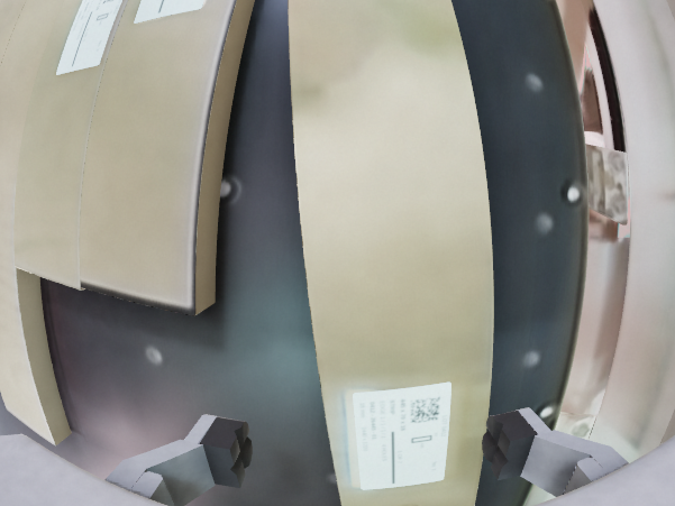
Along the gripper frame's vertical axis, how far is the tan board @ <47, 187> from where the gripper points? It's 3.4 inches up.
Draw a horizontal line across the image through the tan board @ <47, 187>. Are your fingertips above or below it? The fingertips appear below the tan board @ <47, 187> in the image.
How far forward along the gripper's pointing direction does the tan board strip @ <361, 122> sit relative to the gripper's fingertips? 1.1 inches ahead.
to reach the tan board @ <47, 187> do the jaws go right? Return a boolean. False
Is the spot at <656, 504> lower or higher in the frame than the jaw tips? The spot at <656, 504> is lower in the frame.
